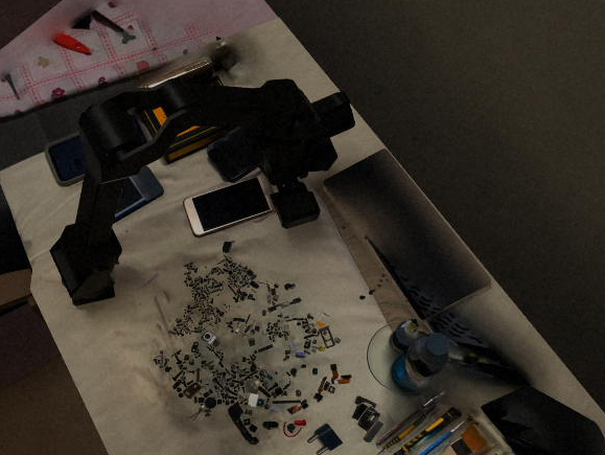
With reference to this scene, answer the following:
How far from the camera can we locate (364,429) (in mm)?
1032

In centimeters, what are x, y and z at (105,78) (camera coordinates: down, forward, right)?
(-26.7, 126.6, -35.6)

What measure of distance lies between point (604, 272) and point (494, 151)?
0.920ft

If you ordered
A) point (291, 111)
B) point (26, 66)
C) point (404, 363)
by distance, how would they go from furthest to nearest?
point (26, 66) → point (404, 363) → point (291, 111)

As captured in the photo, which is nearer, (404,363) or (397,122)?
(404,363)

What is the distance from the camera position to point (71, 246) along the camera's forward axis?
97.6cm

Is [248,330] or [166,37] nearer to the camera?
[248,330]

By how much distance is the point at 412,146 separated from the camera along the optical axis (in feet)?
5.01

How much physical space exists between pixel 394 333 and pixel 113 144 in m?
0.52

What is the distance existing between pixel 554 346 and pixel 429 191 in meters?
0.42

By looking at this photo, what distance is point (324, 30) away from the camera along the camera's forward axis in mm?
1601

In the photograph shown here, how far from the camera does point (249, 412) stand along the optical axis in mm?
1035

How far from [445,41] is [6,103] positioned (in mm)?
775

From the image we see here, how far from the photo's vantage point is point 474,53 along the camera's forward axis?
116.2 cm

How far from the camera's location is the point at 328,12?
1535mm

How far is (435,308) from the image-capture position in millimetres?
1097

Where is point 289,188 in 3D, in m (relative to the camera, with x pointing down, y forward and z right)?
(-0.060, 1.081, -0.019)
